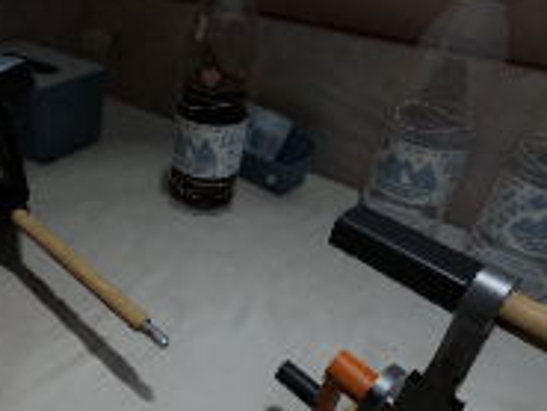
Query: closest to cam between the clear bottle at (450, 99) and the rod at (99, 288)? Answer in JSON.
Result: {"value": "rod"}
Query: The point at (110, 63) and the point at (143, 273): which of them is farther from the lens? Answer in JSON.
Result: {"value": "point at (110, 63)"}
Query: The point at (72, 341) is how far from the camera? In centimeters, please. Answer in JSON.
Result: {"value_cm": 30.4}
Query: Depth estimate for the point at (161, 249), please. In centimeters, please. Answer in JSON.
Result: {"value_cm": 40.6}
